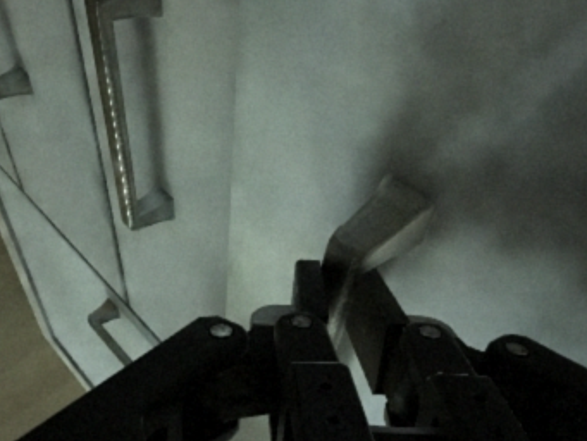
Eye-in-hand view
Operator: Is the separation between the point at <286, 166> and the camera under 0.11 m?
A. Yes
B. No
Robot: B
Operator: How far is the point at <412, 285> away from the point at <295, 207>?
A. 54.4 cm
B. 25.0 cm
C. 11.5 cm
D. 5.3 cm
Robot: D
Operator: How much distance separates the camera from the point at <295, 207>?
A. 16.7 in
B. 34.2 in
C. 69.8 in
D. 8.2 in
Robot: D
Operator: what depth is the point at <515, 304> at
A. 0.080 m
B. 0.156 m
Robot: B
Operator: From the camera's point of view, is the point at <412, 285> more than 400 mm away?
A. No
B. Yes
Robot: A
